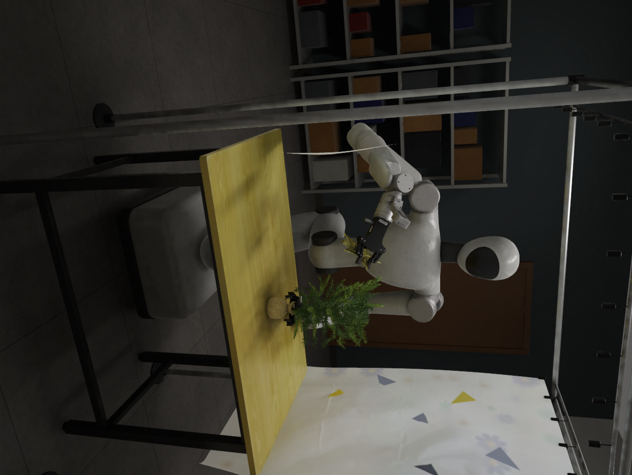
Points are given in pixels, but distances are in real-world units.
| the spot at (100,277) to the spot at (130,193) straight line | 0.39 metres |
| measured depth of the spot at (276,209) | 1.72 metres |
| closest to lens, the spot at (145,104) or the spot at (175,441) | The spot at (175,441) |
| the spot at (17,411)–the spot at (276,209) distance | 1.04 metres |
| 3D dist the spot at (31,217) to the spot at (175,441) | 0.87 metres |
| lens-to-spot at (31,217) distance | 1.61 metres |
| farther from camera (the spot at (17,411) vs the spot at (130,193)) | The spot at (130,193) |
